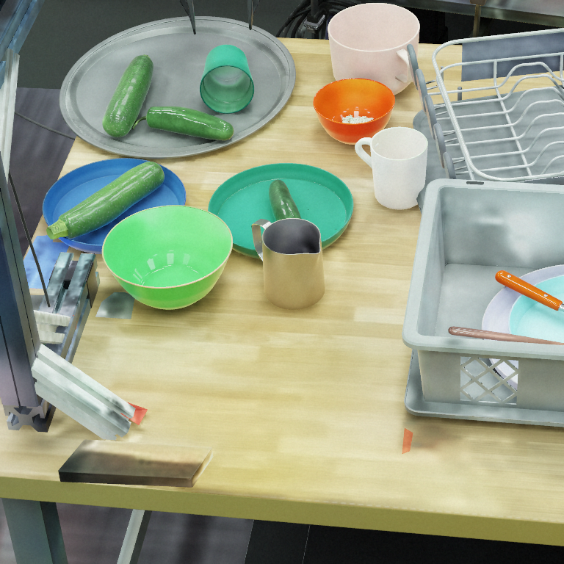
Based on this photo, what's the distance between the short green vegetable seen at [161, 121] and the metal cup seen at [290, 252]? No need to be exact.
0.4 m
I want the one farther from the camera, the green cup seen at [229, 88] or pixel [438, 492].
The green cup seen at [229, 88]
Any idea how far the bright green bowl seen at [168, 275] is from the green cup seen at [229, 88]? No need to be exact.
0.4 m
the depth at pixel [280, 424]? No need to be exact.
1.9 m
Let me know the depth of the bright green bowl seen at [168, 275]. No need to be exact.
2.1 m
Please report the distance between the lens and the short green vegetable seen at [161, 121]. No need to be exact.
2.3 m
